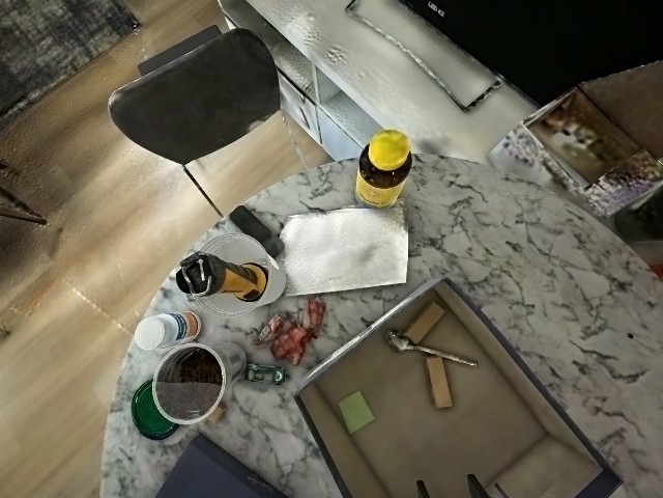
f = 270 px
### Find the distance between the dark grey chair @ x=217, y=92 and the open box @ x=492, y=404. (Unit: centimetres)
86.9 centimetres

### From the camera, how far is the dark grey chair @ x=217, y=92 (centimetres)?
65.8 centimetres

### What's the distance to the open box @ x=492, y=404 from the camera position (centimetres)?
44.1 centimetres

